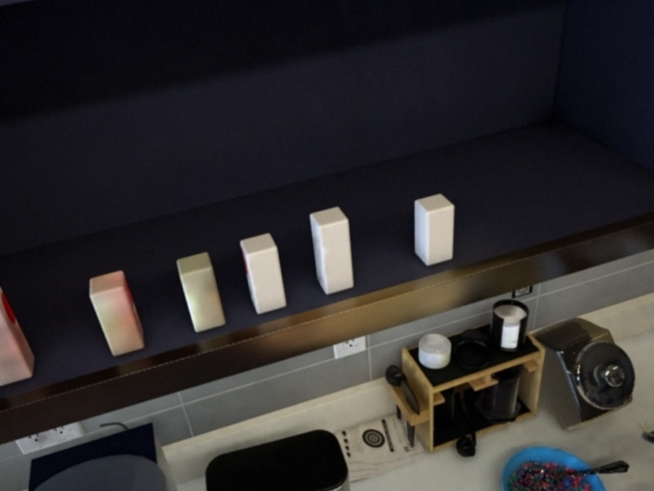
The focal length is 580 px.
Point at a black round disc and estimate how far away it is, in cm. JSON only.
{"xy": [473, 354], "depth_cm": 116.8}
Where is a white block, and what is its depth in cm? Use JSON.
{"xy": [433, 208], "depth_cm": 68.5}
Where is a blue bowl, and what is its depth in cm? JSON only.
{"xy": [544, 452], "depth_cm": 112.6}
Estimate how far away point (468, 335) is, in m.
1.217
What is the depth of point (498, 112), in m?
0.991
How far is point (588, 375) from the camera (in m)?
1.128
